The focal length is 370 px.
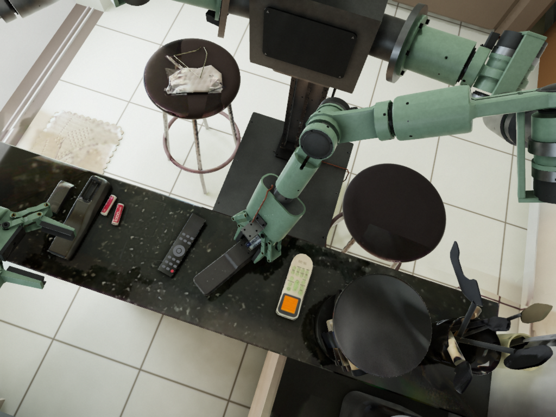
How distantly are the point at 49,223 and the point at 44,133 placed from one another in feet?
6.255

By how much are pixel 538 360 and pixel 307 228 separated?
117.1cm

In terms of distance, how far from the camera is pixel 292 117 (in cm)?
159.3

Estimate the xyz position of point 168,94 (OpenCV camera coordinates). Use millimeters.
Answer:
(-436, -451, 1485)

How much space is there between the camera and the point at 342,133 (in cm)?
57.5

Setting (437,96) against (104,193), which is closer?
(437,96)

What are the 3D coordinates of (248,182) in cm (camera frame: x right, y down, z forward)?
(-13.8, -12.0, 175.0)

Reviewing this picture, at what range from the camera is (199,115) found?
148.6cm

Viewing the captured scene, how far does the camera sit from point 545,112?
0.438 metres

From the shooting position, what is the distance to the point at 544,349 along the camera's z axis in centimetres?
57.0

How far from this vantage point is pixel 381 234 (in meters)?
1.349

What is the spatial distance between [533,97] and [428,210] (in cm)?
100.8

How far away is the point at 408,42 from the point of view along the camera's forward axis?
0.774m

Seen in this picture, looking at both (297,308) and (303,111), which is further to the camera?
(303,111)

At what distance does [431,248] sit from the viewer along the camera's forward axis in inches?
53.12

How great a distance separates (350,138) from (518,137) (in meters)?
0.218

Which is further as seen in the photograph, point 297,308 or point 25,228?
point 297,308
